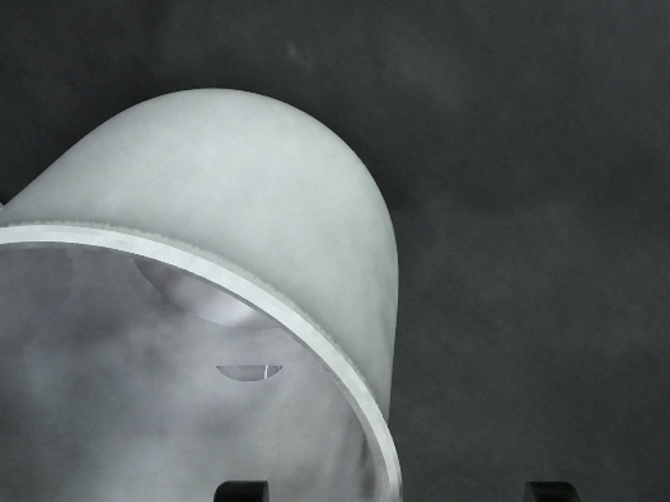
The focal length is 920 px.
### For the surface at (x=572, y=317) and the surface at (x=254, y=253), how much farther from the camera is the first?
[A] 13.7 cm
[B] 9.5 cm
[B]

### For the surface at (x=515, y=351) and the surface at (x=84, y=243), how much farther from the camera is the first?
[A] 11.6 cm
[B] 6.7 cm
[A]

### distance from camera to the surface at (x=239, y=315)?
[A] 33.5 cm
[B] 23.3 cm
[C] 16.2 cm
[B]

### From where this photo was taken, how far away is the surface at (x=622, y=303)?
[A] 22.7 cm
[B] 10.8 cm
[A]

